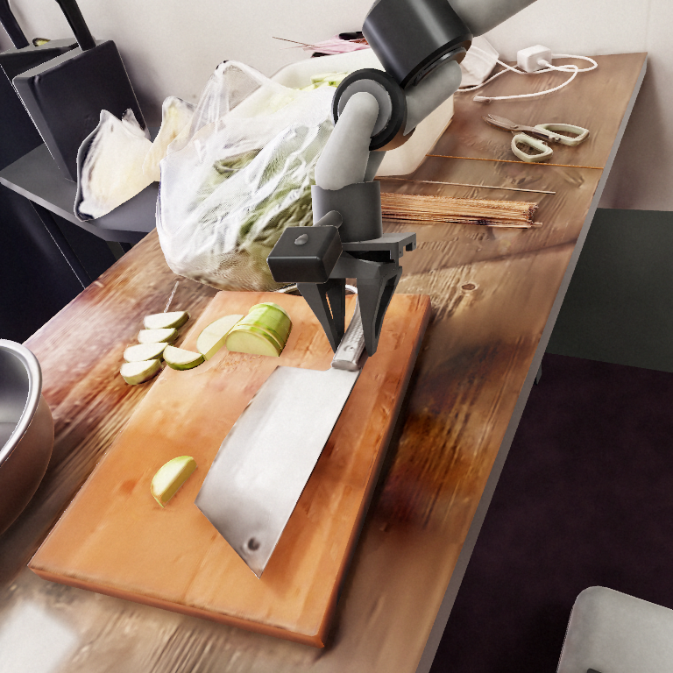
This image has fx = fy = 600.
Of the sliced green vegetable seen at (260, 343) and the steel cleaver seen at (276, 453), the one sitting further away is the sliced green vegetable.
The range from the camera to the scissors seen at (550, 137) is 82.8 centimetres.
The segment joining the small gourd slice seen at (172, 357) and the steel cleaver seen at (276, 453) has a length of 21.4 centimetres.
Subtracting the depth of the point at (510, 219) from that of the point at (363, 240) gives -22.9 centimetres.
